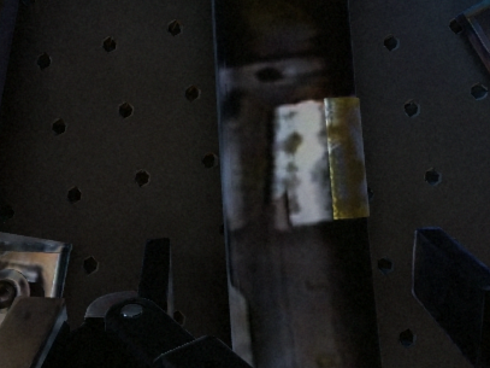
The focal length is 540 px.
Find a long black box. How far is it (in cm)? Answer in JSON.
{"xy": [283, 310], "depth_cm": 16.1}
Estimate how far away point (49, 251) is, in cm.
18.2
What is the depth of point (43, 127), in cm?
19.9
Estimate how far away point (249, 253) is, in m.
0.163
